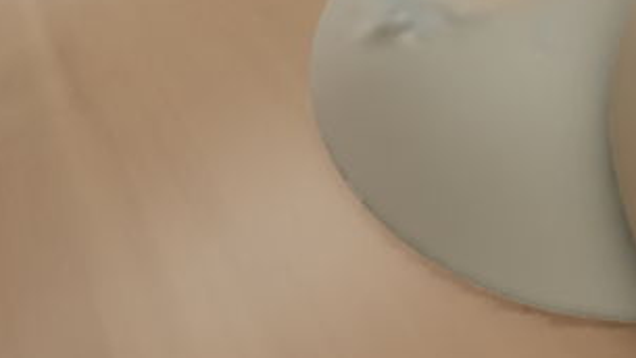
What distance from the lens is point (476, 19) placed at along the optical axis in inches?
2.96

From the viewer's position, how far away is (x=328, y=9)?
0.082 metres

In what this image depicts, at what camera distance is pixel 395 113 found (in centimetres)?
7.3

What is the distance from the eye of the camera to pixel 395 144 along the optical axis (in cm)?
7.1

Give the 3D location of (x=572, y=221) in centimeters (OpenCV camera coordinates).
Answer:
(3.2, 0.5, 6.3)

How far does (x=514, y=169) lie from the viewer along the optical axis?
6.6 cm

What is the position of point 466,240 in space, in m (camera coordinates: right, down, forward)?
(0.019, 0.007, 0.065)

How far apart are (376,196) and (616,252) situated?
30 mm

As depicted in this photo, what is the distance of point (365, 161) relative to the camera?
0.071m

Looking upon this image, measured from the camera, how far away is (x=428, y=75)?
0.242 ft

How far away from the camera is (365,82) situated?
76mm

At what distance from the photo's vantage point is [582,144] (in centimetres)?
6.6

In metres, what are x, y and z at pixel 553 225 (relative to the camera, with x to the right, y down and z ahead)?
(0.030, 0.005, 0.063)
